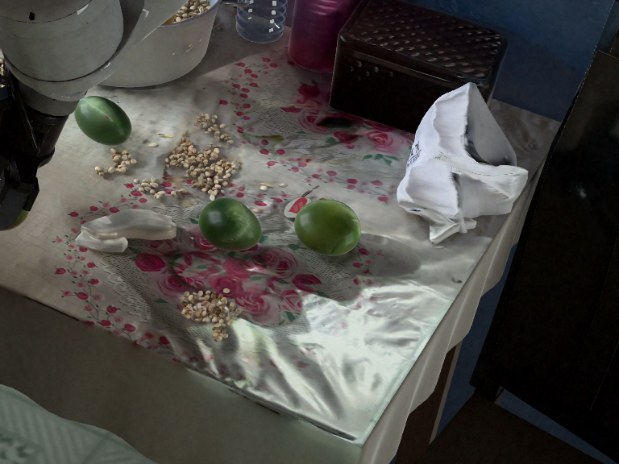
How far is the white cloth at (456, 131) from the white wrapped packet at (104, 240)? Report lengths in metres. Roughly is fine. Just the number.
0.5
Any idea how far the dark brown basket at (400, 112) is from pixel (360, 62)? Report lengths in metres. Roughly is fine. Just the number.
0.1
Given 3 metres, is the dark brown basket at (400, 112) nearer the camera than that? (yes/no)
Yes.
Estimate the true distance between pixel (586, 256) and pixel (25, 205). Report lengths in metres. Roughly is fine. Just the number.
0.8
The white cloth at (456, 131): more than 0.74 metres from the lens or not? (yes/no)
Yes.
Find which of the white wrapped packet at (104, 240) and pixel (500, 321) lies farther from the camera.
pixel (500, 321)
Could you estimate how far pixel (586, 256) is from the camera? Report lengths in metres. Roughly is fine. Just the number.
1.8
